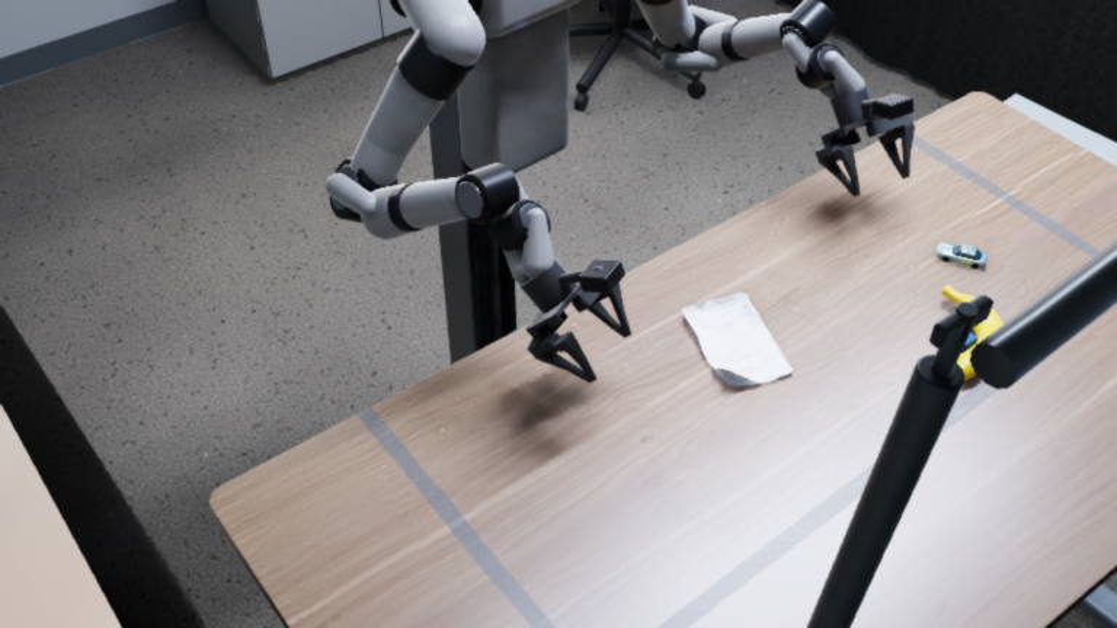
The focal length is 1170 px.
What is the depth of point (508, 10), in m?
1.624
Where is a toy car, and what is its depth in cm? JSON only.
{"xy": [975, 256], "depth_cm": 171.2}
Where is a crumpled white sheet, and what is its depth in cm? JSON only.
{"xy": [748, 343], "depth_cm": 160.6}
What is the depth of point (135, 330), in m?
2.912
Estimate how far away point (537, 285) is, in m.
1.431
